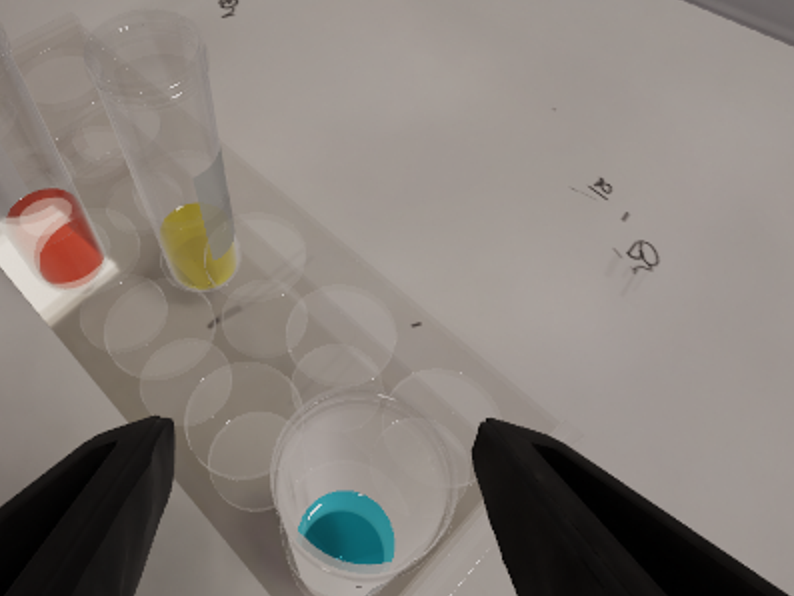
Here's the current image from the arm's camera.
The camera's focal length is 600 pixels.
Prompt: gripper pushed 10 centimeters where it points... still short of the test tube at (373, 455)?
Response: No

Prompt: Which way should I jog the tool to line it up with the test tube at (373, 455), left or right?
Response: For the test tube at (373, 455), it's right.

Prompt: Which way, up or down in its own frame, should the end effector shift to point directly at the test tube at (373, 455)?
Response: It's down.

